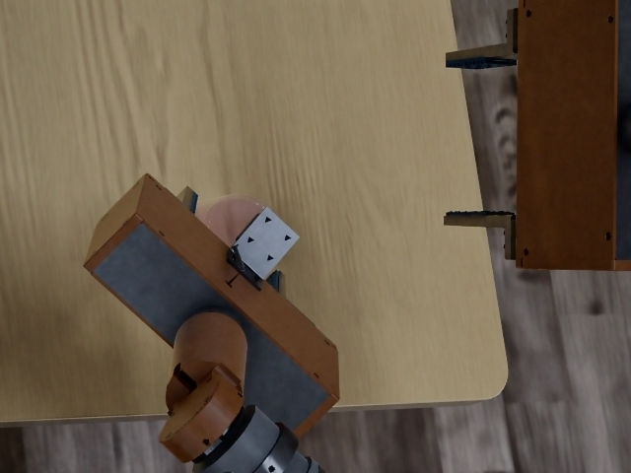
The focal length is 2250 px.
- Roughly how far is the point at column 430, row 197 from the point at column 105, row 444 in the actual scene in meters? Answer in a sentence.
- The direct distance between the point at column 430, row 197 and the point at column 105, row 444 works out to 0.74 m.
- Roughly how far is the point at column 589, row 388 from the point at column 614, row 442 in the actual scene in meters? Answer in a sentence.
- The direct distance between the point at column 589, row 388 and the point at column 614, row 442 works out to 0.07 m.
- Roughly how far is the point at column 296, row 46 from the point at column 488, row 416 in the actual scene in meters? Answer in a sentence.
- The direct distance between the point at column 296, row 46 and the point at column 488, row 416 works out to 1.00 m.
- What depth would a depth sensor at the camera report for the point at column 105, row 444 in meters? Answer in a sentence.
- The camera is separated from the point at column 105, row 444 by 2.25 m.
- Depth to the point at column 430, row 197, please. In meters, please. Answer in a sentence.
- The distance between the lens and the point at column 430, row 197 is 1.62 m.
- Tell me the distance from the camera to the point at column 589, row 388. In meters, please. Answer in a sentence.
- The point at column 589, row 388 is at a depth of 2.60 m.
